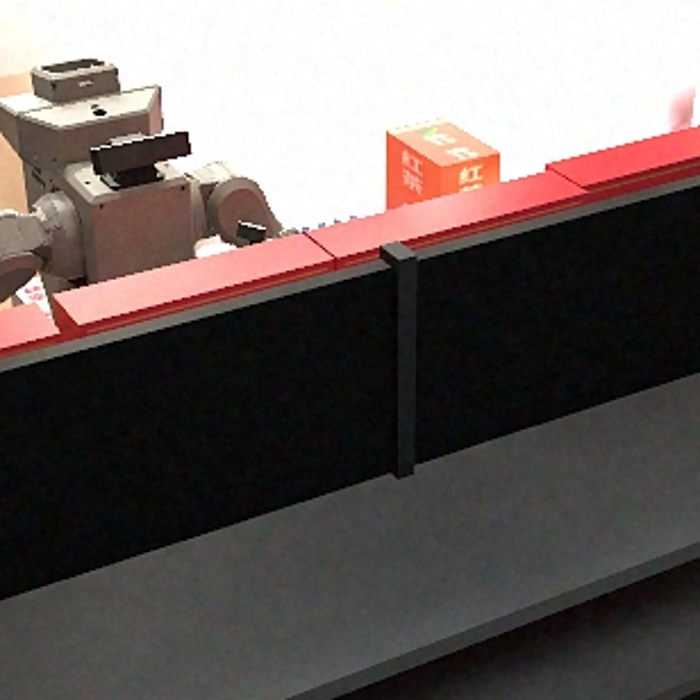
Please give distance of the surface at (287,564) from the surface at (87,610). My estimate is 0.29 metres.
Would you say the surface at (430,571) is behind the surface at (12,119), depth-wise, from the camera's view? no
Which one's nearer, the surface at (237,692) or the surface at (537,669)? Pretty sure it's the surface at (237,692).
